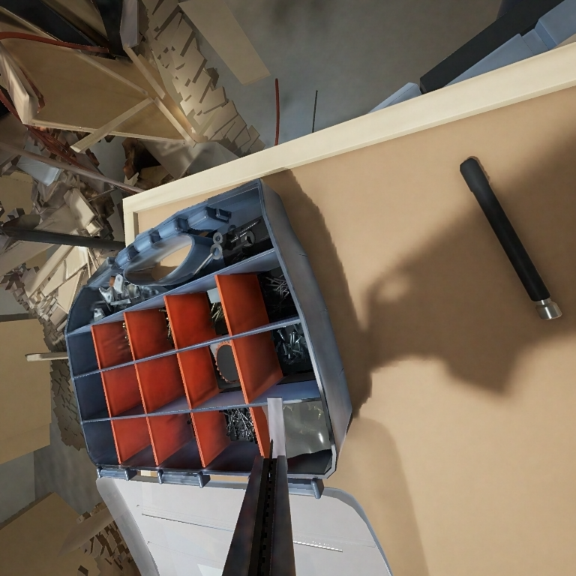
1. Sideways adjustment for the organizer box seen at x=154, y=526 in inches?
left by 5.4 inches
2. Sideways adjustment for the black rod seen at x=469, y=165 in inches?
right by 4.7 inches
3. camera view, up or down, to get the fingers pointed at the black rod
up
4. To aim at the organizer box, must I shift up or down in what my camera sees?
down
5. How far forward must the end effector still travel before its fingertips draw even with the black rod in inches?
roughly 0.8 inches
